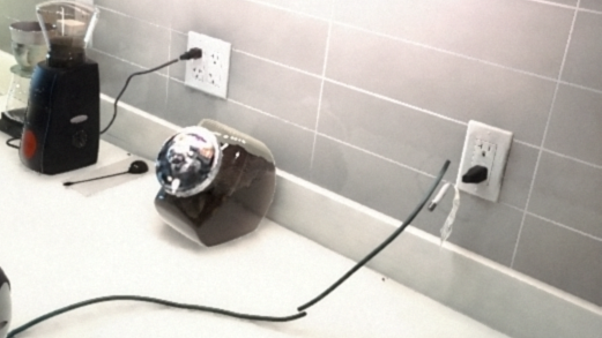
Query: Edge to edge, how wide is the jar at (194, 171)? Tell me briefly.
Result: Something like 0.13 meters.
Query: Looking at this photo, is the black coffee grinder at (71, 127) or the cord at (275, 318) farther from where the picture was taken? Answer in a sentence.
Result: The black coffee grinder is more distant.
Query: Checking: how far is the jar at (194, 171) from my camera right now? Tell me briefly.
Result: About 1.36 meters.
